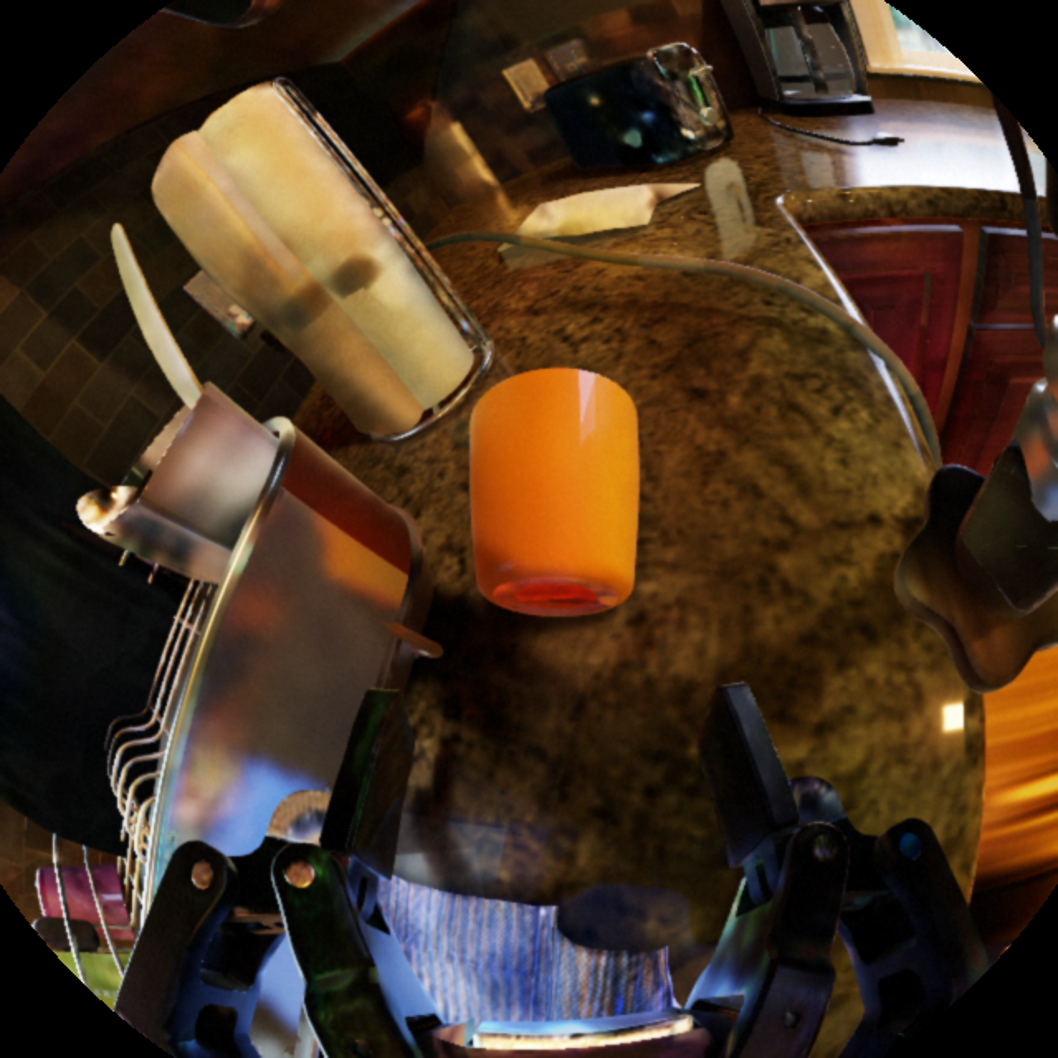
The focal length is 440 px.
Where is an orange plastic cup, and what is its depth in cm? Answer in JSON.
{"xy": [524, 491], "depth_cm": 14.5}
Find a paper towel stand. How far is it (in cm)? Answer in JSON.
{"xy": [347, 172], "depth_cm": 20.3}
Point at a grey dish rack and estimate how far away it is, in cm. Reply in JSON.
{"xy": [311, 619], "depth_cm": 12.6}
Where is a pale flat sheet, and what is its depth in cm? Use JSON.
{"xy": [625, 207], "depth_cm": 37.9}
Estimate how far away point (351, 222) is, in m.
0.220
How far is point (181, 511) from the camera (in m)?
0.096
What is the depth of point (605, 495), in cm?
14.8
